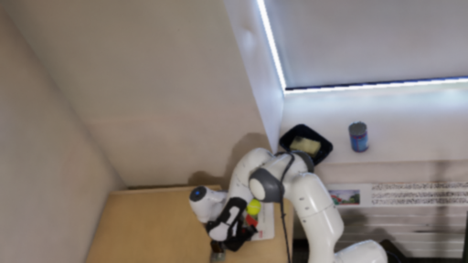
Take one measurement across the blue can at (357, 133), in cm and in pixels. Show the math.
Physical size: about 13.1 cm
Edges: (356, 121), (360, 152)
Size in pixels = sqrt((360 - 356)^2 + (152 - 121)^2) = 31 px
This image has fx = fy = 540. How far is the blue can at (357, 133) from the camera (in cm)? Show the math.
Distance from the camera = focal length * physical size / size in pixels = 540 * 13.1 / 31 = 228.2 cm
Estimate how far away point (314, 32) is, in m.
2.270
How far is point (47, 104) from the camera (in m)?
2.111
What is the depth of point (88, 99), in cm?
221.6
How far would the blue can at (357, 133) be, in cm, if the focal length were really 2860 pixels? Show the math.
Distance from the camera = focal length * physical size / size in pixels = 2860 * 13.1 / 31 = 1208.6 cm
